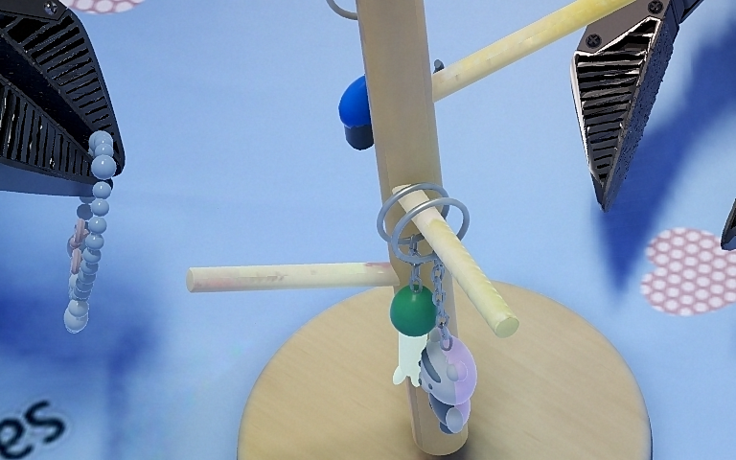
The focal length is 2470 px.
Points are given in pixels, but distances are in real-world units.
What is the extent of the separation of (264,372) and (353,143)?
154mm

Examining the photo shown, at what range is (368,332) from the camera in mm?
878

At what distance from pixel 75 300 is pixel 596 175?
185 millimetres

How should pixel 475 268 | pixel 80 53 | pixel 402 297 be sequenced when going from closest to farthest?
pixel 475 268 → pixel 402 297 → pixel 80 53

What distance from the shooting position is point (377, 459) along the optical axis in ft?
2.763

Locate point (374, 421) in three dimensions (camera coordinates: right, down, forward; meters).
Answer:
(0.002, 0.066, 0.853)

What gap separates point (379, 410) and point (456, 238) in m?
0.155

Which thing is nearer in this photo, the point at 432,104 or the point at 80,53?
the point at 432,104

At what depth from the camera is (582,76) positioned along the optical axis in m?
0.859

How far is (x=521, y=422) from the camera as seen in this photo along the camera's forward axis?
33.39 inches

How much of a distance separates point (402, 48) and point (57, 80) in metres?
0.156

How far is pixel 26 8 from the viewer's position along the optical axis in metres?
0.799

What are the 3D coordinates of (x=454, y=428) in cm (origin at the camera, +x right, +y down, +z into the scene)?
(2.8, 6.3, 78.6)

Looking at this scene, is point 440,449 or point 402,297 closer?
point 402,297

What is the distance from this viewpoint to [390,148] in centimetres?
72.3

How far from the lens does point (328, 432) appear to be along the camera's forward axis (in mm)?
851

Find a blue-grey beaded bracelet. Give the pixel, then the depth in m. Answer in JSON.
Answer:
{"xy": [82, 273], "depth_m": 0.783}

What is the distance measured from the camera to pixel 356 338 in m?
0.877

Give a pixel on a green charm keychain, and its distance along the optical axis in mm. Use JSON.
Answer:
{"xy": [407, 319], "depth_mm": 763}
